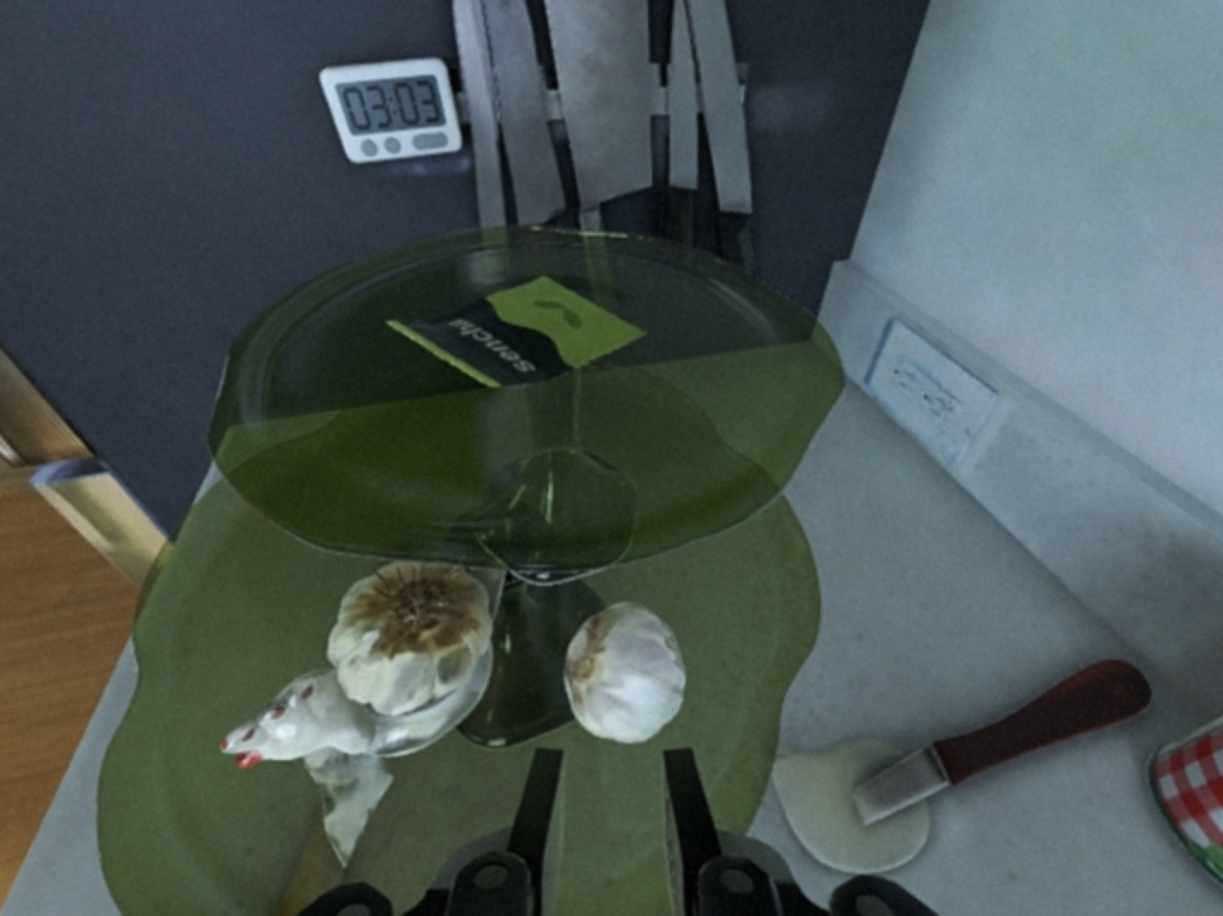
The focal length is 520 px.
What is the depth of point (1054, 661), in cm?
32.9
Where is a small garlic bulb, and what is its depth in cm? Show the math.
Position in the image: (623, 639)
Edges: (567, 691), (681, 657)
Apparent size = √((681 − 567)² + (691 − 657)²) = 119 px
True size ≈ 4.3 cm
Distance = focal length × true size ÷ apparent size = 520 × 4.3 ÷ 119 = 18.8 cm
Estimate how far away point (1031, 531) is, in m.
0.389
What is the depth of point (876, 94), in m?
0.461
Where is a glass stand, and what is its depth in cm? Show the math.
Position in the image: (665, 419)
Edges: (227, 352), (809, 444)
Apparent size = √((809 − 227)² + (444 − 352)²) = 589 px
True size ≈ 19.6 cm
Distance = focal length × true size ÷ apparent size = 520 × 19.6 ÷ 589 = 17.3 cm
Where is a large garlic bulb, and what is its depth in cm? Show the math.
Position in the image: (415, 634)
Edges: (382, 567), (438, 697)
Apparent size = √((438 − 382)² + (697 − 567)²) = 142 px
True size ≈ 4.8 cm
Distance = focal length × true size ÷ apparent size = 520 × 4.8 ÷ 142 = 17.6 cm
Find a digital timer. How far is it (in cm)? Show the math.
Position in the image: (382, 129)
Edges: (332, 116), (453, 102)
Apparent size = √((453 − 332)² + (116 − 102)²) = 122 px
True size ≈ 8.2 cm
Distance = focal length × true size ÷ apparent size = 520 × 8.2 ÷ 122 = 35.0 cm
